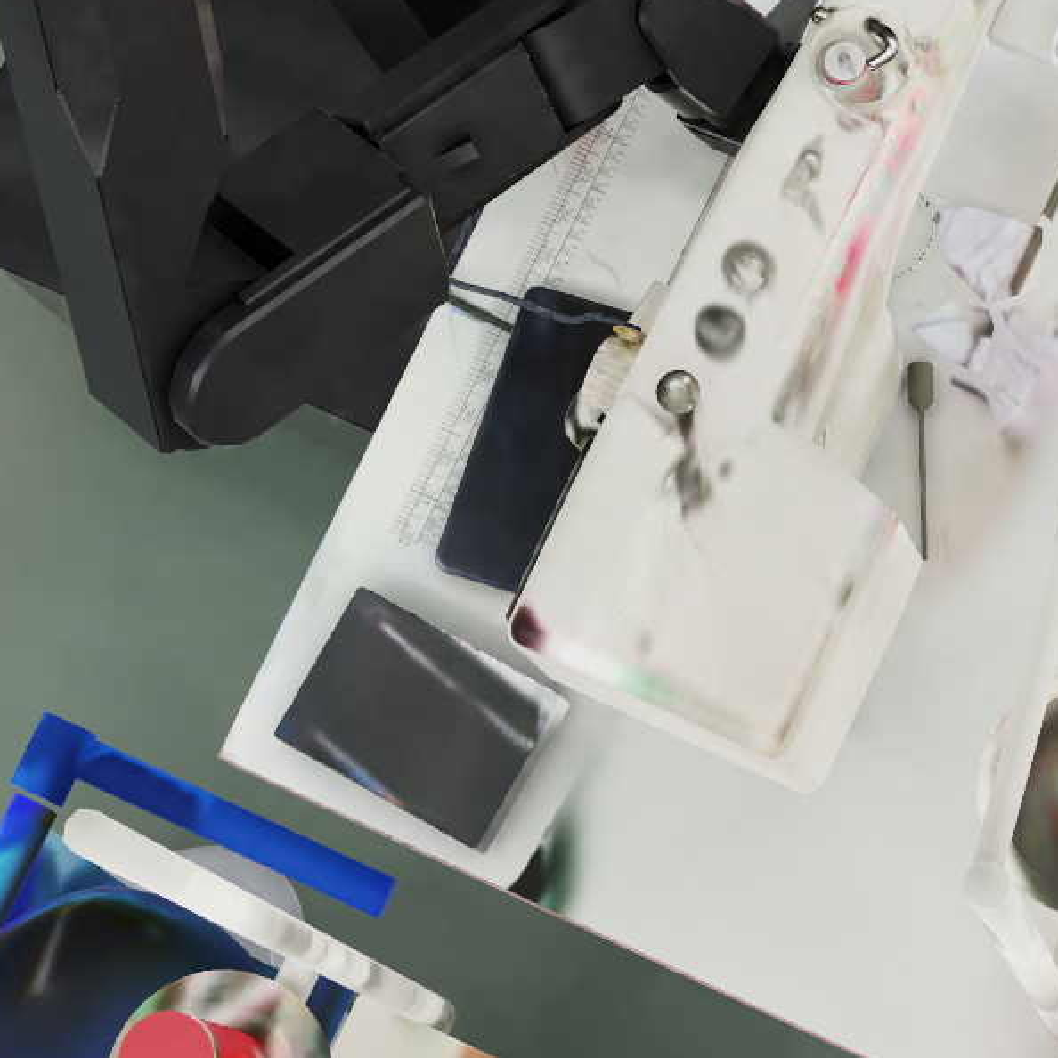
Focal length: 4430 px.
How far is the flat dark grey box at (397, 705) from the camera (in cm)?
244.3
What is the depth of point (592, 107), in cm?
235.6
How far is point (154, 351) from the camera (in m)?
2.192
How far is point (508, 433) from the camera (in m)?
2.459
